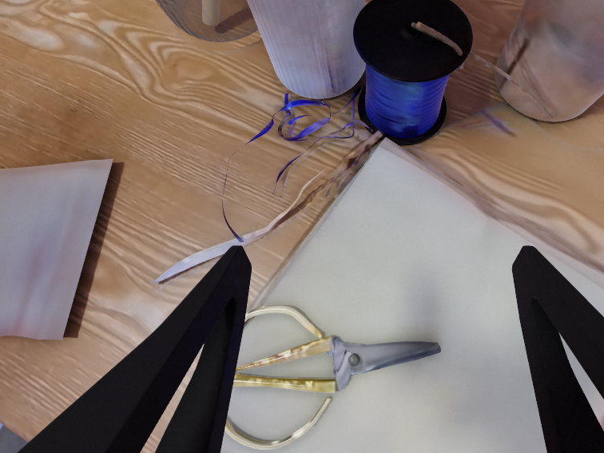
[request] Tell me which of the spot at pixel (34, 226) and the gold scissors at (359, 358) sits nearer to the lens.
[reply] the gold scissors at (359, 358)
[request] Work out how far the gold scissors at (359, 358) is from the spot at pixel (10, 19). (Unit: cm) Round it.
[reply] around 52 cm
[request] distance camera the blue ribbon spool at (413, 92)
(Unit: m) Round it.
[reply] around 0.24 m
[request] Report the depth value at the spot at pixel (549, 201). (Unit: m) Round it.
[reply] around 0.27 m
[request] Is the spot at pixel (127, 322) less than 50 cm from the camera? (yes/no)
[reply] yes
